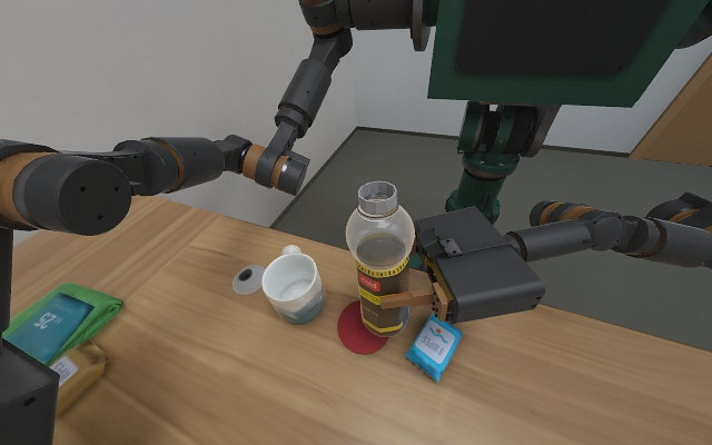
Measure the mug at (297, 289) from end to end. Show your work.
Physical size ≈ 12.5 cm
Edges: (276, 258), (316, 318)
Apparent size = √((316 - 276)² + (318 - 258)²) = 72 px
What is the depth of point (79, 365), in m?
0.371
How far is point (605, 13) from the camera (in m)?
0.322
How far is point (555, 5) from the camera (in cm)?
33.1
